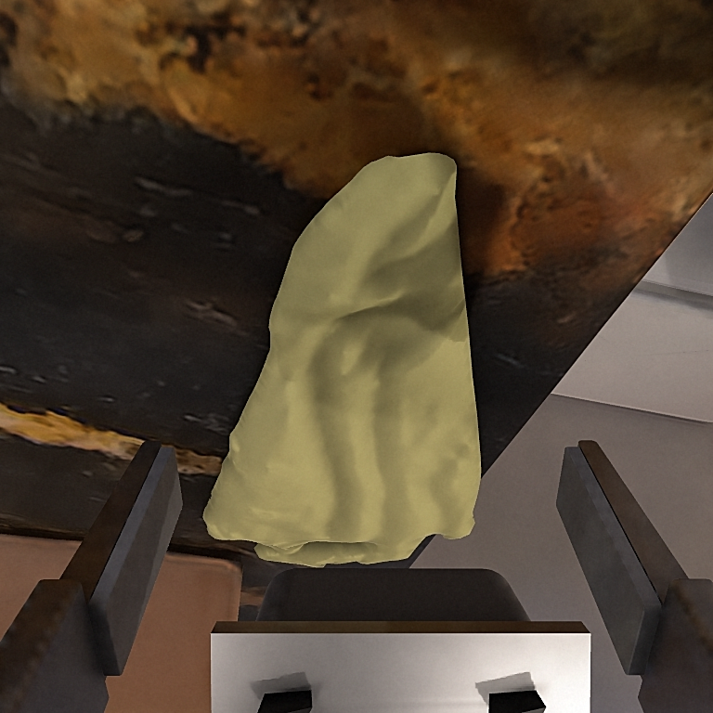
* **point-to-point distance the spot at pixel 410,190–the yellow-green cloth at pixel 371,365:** 6.6 cm
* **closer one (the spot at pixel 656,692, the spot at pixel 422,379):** The spot at pixel 656,692
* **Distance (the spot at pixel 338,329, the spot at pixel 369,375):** 2.2 cm
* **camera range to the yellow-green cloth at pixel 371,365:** 21.6 cm
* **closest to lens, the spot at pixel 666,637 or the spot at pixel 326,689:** The spot at pixel 326,689
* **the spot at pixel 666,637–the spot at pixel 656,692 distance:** 1.1 cm
